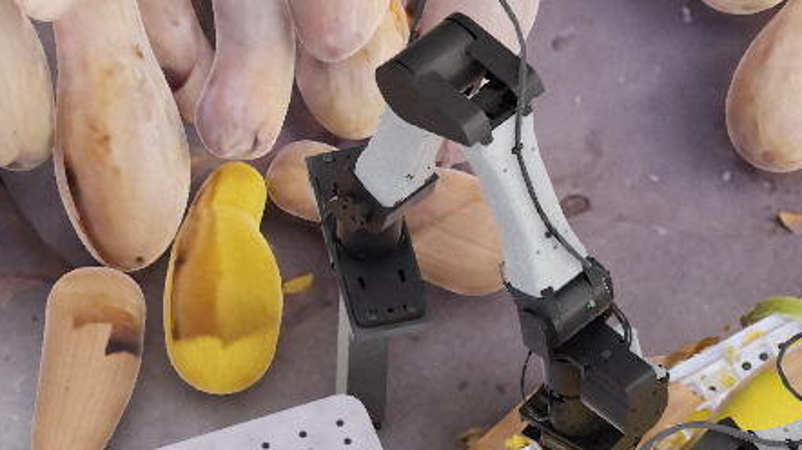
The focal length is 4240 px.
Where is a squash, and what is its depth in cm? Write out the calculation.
Pixel: (82, 351)
Endpoints: (41, 355), (139, 366)
Size in pixels = sqrt((139 - 41)**2 + (366 - 355)**2) = 99 px
Real size ~ 10.1 cm
Depth = focal length * real size / size in pixels = 4240 * 10.1 / 99 = 432.6 cm
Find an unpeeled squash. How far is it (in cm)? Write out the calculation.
Pixel: (142, 196)
Endpoints: (54, 142), (175, 102)
Size in pixels = sqrt((175 - 54)**2 + (142 - 102)**2) = 127 px
Real size ~ 13.4 cm
Depth = focal length * real size / size in pixels = 4240 * 13.4 / 127 = 447.4 cm
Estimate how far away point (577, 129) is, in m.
4.589
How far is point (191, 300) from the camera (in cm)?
433.3
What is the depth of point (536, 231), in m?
3.772
